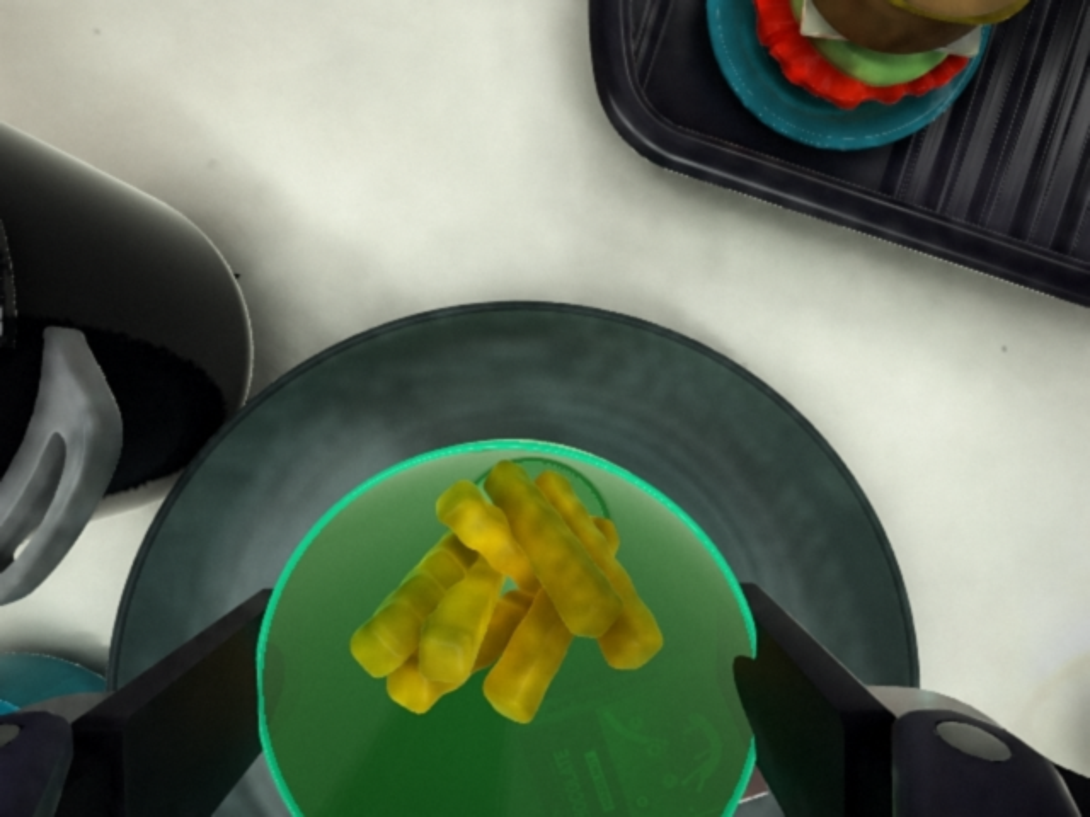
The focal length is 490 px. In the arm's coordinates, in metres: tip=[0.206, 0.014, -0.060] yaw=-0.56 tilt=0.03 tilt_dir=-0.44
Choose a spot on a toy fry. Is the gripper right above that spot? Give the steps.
Toy fry: pixel (537, 654)
Where the gripper would land: (518, 563)
Gap right in the image ≈ 0.005 m
Gap up in the image ≈ -0.016 m
Image right, in the arm's axes = (cos(yaw), sin(yaw)) = (cos(-0.56), sin(-0.56)) = (0.847, -0.531)
Image up, in the arm's axes = (-sin(yaw), cos(yaw)) = (0.531, 0.847)
Move = gap right · image right + gap up · image up = 0.005 · (0.847, -0.531) + (-0.016) · (0.531, 0.847) = (-0.004, -0.016) m
New position = tip + move = (0.206, 0.014) + (-0.004, -0.016) = (0.202, -0.002) m
Distance to move = √((-0.004)² + (-0.016)²) = 0.016 m
Lined up (within 0.02 m)? 0.016 < 0.02, so yes
